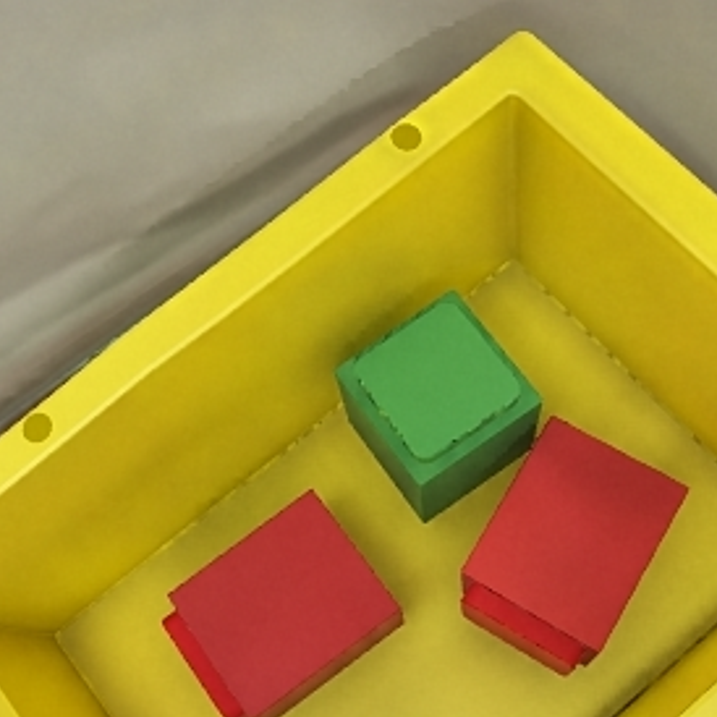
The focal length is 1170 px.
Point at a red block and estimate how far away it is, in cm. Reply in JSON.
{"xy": [608, 508], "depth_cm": 23.5}
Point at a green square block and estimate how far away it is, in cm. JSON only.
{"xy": [440, 396], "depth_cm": 23.6}
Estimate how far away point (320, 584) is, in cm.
23.8
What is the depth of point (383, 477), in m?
0.275
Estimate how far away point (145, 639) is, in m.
0.271
